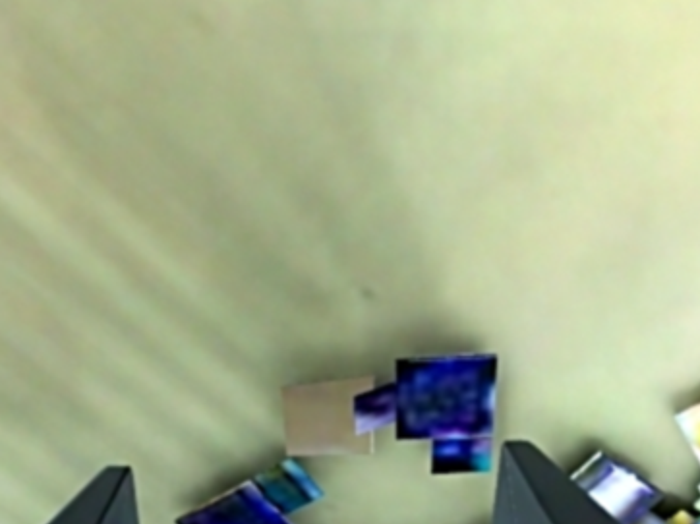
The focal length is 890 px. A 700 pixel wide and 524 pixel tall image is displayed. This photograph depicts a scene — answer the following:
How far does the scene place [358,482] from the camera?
0.122 metres

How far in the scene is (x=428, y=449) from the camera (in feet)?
0.393

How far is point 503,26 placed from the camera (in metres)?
0.091

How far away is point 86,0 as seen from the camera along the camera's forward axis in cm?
8.6

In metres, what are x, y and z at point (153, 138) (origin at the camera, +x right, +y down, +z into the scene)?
(-0.021, -0.013, 0.095)

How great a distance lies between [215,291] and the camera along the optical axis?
0.345ft

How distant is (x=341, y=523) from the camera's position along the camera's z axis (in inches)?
4.95

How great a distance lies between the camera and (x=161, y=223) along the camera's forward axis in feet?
0.328

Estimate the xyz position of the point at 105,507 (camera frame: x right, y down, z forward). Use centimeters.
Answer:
(-2.4, 2.4, 8.7)

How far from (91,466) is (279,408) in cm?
2.7

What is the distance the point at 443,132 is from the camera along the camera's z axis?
0.316 ft

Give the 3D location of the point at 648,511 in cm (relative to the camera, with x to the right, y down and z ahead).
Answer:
(4.0, 3.3, 12.3)

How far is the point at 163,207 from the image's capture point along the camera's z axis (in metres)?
0.099
